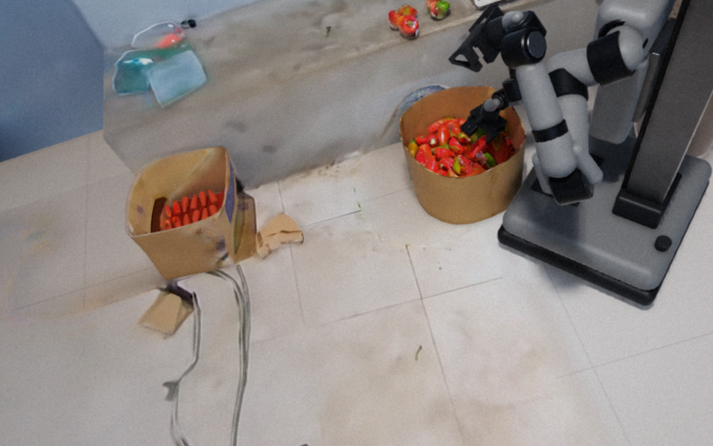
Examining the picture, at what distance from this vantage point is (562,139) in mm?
1097

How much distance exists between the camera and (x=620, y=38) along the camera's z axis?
3.862ft

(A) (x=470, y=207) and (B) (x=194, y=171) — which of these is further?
(B) (x=194, y=171)

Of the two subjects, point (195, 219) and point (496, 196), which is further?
point (195, 219)

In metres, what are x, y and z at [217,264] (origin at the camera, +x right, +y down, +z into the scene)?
(-0.501, 0.149, 2.110)

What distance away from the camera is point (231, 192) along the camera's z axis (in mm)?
1989

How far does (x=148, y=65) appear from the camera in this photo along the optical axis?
2060 mm

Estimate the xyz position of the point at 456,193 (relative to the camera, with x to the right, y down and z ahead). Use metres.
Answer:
(0.316, -0.093, 1.871)

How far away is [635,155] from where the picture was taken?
1.56 meters

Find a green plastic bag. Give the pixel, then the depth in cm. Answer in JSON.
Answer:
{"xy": [131, 77], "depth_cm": 204.8}

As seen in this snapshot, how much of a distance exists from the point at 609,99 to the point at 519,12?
0.43 metres

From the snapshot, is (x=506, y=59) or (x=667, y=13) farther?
(x=667, y=13)

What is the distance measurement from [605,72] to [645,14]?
0.438 ft

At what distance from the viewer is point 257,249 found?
2.12 meters

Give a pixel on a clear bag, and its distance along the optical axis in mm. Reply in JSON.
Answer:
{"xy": [171, 36], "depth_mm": 2100}

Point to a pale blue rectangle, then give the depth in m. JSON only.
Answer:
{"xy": [165, 86], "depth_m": 1.997}

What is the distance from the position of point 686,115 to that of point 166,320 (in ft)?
5.52

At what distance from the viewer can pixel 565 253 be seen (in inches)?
68.94

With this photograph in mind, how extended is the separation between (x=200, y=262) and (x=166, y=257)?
0.12 m

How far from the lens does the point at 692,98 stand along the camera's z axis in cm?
131.2

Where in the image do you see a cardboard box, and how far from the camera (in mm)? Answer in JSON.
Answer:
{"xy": [185, 249], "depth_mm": 1999}
